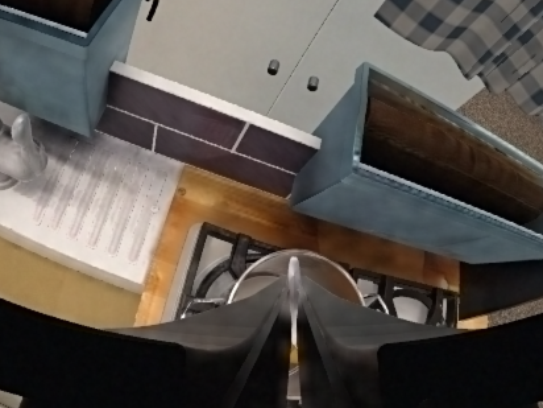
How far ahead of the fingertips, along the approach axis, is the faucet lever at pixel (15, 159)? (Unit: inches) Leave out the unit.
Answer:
4.3
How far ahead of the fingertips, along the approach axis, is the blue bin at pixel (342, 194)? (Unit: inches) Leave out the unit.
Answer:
4.4
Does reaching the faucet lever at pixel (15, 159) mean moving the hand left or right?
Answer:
left
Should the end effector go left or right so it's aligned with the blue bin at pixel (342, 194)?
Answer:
right
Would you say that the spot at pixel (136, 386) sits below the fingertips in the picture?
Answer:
yes
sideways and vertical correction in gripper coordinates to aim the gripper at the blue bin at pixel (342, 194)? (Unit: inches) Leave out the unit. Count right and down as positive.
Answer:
1.1, 1.8
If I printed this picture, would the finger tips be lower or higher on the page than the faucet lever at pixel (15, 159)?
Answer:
lower
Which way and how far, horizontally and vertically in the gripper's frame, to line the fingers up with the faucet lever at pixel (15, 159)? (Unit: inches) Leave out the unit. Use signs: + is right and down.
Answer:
-7.8, 0.8
